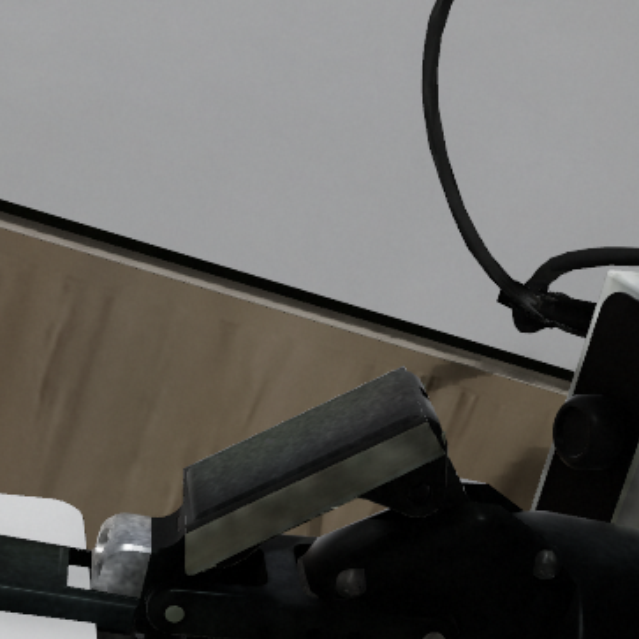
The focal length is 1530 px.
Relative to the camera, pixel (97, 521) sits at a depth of 0.635 meters.
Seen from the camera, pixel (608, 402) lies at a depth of 0.420 meters.
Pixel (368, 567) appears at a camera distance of 0.334 meters.
